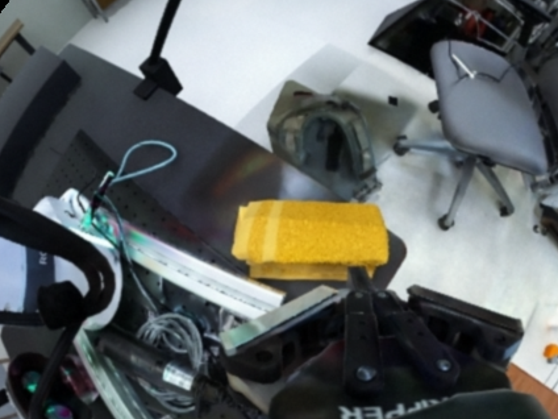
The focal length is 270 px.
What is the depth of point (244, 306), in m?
0.279
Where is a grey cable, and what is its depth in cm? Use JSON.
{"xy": [196, 355], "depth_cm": 27.4}
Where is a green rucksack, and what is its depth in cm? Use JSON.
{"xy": [348, 152], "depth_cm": 72.6}
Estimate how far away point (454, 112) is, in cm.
58.6
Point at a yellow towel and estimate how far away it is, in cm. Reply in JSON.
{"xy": [321, 240], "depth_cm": 28.4}
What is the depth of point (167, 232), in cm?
33.2
